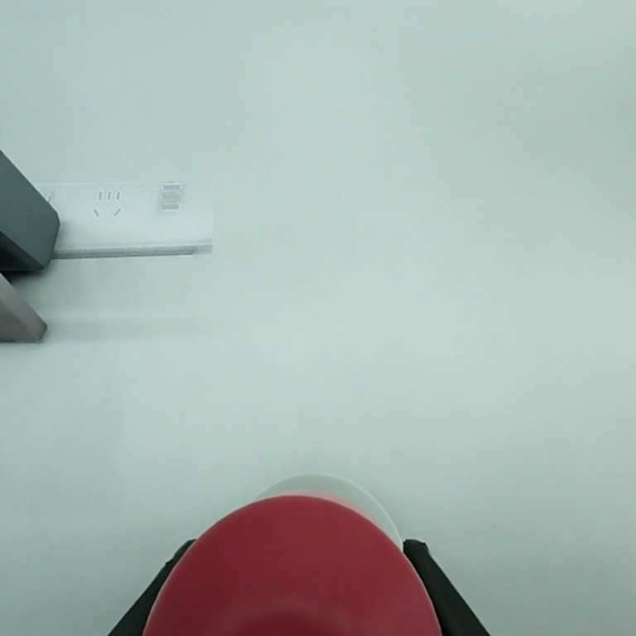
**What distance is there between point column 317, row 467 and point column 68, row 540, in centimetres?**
13.5

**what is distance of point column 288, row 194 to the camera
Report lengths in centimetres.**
28.9

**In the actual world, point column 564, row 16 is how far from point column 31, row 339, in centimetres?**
58.0

